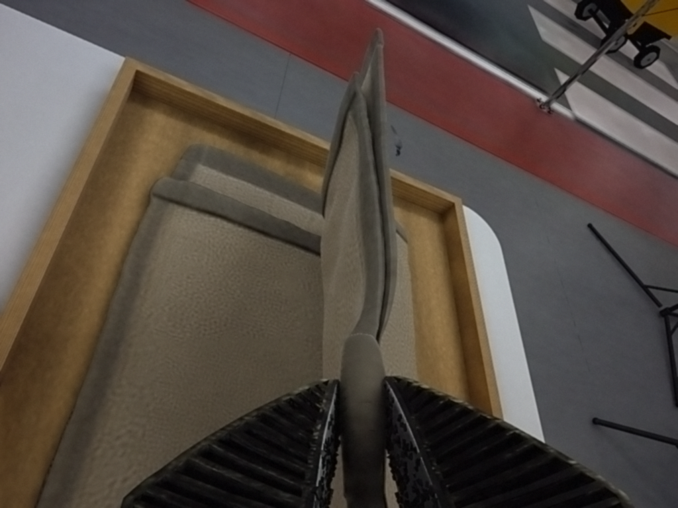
Operator: Does the TCP fall short of the wooden tray wall at (x=42, y=251) after 21 cm along its heading?
Robot: No.
Operator: what sideways move puts the gripper in line with the wooden tray wall at (x=42, y=251) in centimetres? Number only. Positive means right.
Robot: -13.4
